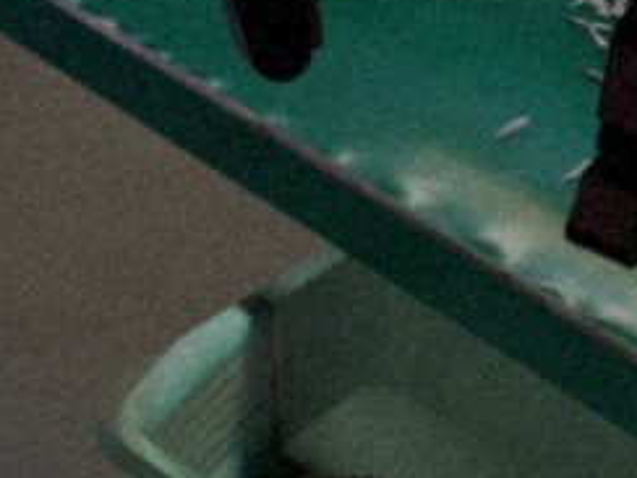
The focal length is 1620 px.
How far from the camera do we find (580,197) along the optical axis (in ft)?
1.785

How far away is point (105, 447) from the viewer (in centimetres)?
63.5

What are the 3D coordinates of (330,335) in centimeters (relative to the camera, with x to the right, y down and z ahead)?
(0.6, 4.5, 76.1)

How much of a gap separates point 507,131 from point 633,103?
196mm

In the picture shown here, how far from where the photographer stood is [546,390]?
752 mm

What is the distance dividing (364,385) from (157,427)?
0.152 metres

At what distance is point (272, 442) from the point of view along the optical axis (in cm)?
73.9

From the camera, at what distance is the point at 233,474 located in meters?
0.719

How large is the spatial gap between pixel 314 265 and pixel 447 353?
8.3cm

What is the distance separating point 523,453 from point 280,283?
0.144m

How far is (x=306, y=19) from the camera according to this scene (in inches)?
16.00

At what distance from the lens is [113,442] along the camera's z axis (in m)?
0.630

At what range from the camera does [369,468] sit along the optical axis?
746 mm

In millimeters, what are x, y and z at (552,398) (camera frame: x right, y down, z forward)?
(109, 75, 751)

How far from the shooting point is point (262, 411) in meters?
0.727

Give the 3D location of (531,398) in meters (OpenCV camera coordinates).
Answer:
(0.100, 0.075, 0.757)
